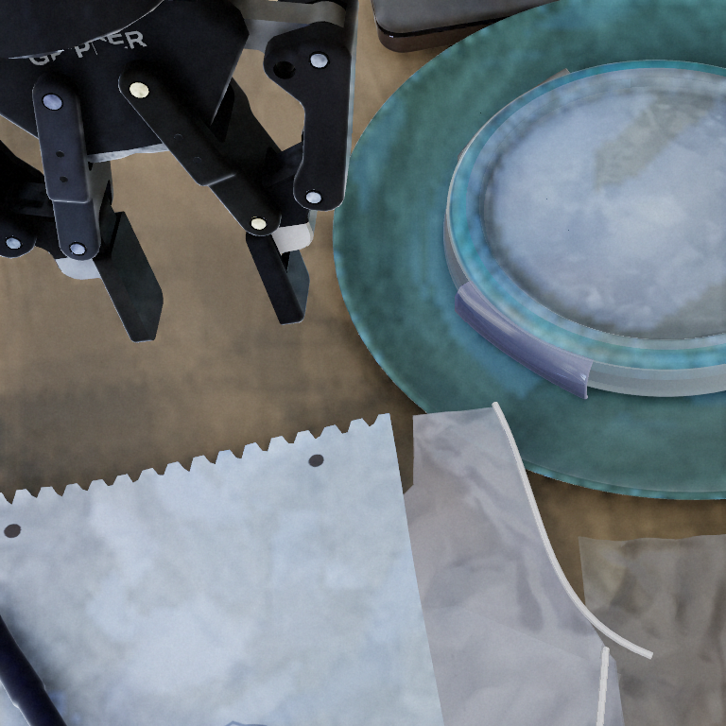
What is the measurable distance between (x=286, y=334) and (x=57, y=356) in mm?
90

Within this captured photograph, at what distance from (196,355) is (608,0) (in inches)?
9.56

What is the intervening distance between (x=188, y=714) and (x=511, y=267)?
0.219 m

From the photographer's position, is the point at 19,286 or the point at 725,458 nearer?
the point at 725,458

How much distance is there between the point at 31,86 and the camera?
0.492 meters

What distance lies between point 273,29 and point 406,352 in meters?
0.218

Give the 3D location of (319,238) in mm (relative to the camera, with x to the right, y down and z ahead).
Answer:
(-18, -50, 733)

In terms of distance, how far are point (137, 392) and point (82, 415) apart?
0.074 ft

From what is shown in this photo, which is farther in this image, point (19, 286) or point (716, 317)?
point (19, 286)

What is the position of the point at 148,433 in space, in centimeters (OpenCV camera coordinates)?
(-8.0, 2.6, 68.0)

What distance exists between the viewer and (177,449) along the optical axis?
2.211ft

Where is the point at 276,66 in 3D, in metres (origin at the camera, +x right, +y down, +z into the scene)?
(-0.023, -0.078, 0.480)

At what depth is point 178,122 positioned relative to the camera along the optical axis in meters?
0.488

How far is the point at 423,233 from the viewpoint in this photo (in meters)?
0.723

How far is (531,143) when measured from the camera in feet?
2.398

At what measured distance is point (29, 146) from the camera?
2.562 ft

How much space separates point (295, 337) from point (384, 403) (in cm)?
4.8

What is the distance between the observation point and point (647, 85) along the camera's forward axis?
2.443 ft

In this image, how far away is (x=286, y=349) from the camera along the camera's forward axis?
0.699m

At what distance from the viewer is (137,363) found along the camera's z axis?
70.1 centimetres

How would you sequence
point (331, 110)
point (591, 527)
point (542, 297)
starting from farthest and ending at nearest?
1. point (542, 297)
2. point (591, 527)
3. point (331, 110)

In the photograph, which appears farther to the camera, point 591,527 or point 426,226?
point 426,226

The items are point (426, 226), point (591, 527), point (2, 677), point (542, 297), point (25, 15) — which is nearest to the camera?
point (25, 15)
